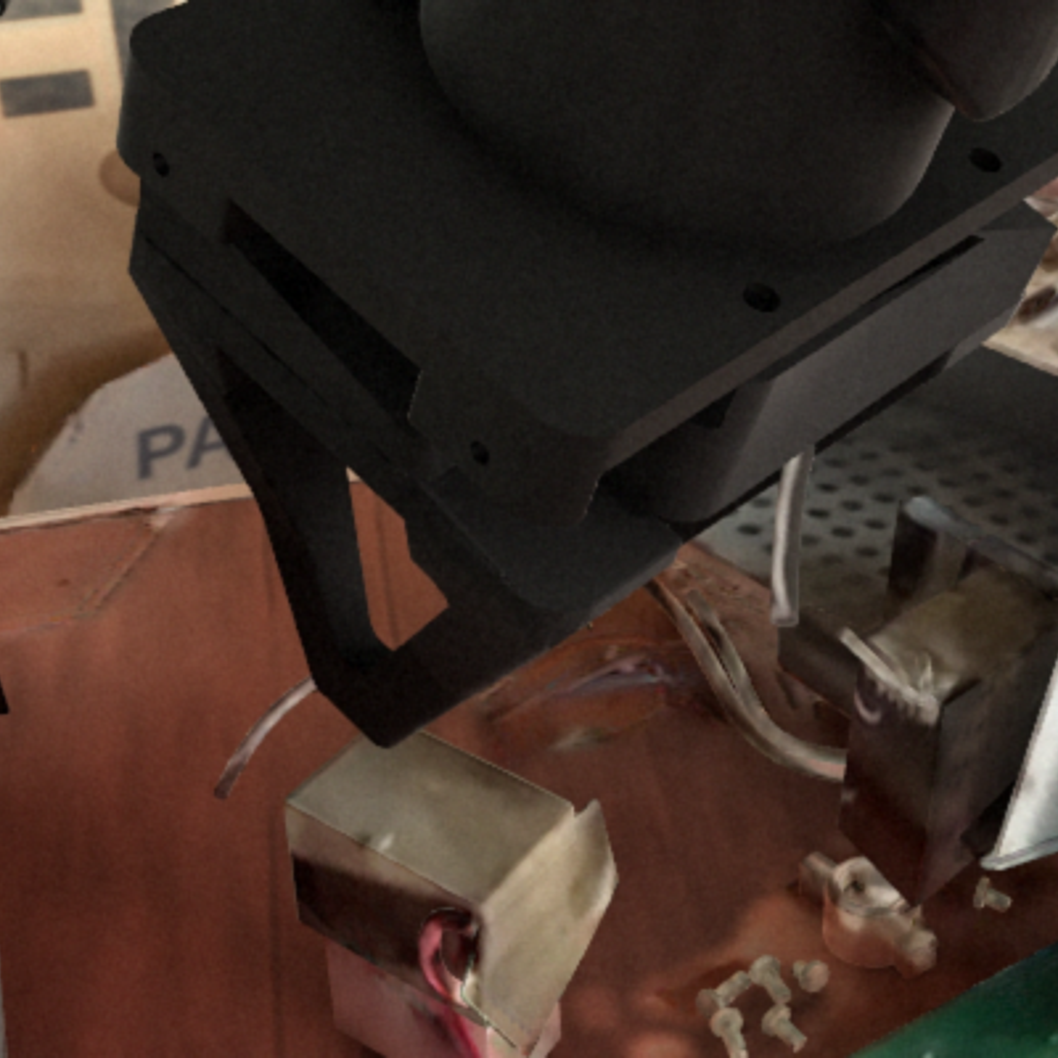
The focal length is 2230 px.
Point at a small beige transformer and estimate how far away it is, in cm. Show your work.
Pixel: (495, 892)
Edge pixels: (288, 849), (580, 960)
Size in the image = √((580 - 288)² + (960 - 849)²) = 312 px
True size ≈ 4.9 cm
Distance = focal length · true size / size in the image = 2230 · 4.9 / 312 = 35.0 cm
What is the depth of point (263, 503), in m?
0.27
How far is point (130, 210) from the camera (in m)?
0.63
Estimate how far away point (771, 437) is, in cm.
23.6
